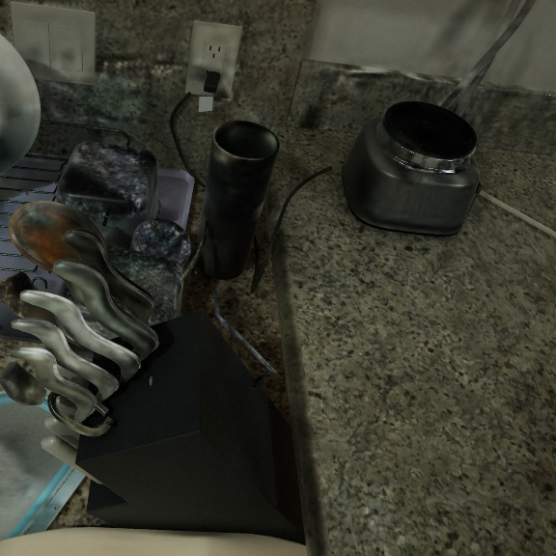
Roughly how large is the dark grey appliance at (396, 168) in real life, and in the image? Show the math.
True size ~ 18.2 cm
Edge pixels: (341, 168), (478, 168)
Size in pixels = 478 - 341 = 137 px
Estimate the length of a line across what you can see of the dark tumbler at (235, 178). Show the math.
True size ~ 22.5 cm
Edge pixels: (211, 277), (250, 121)
Size in pixels = sqrt((250 - 211)**2 + (277 - 121)**2) = 161 px
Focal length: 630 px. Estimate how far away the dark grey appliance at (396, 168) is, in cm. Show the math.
Distance = focal length * true size / size in pixels = 630 * 18.2 / 137 = 83.7 cm
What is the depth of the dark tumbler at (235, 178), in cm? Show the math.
Distance = focal length * true size / size in pixels = 630 * 22.5 / 161 = 88.0 cm
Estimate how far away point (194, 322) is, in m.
0.565
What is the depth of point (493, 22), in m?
0.901
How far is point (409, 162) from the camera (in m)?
0.800
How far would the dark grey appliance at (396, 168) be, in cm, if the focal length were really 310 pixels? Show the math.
Distance = focal length * true size / size in pixels = 310 * 18.2 / 137 = 41.2 cm
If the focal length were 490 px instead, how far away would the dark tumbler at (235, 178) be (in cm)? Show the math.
Distance = focal length * true size / size in pixels = 490 * 22.5 / 161 = 68.5 cm
